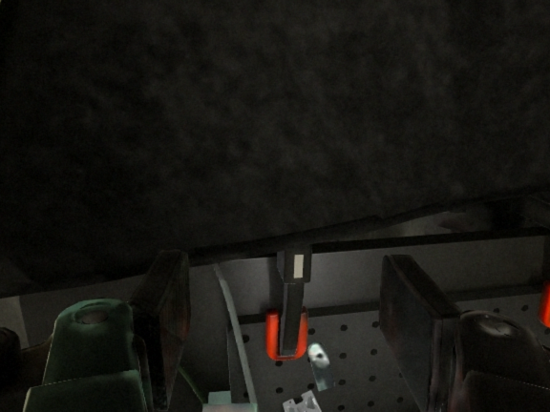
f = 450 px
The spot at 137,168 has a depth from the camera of 209 millimetres.
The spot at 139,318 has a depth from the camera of 84 millimetres.
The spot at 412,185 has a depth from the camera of 234 millimetres.
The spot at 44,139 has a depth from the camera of 199 millimetres.
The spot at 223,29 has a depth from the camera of 197 millimetres.
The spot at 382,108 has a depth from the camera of 219 millimetres.
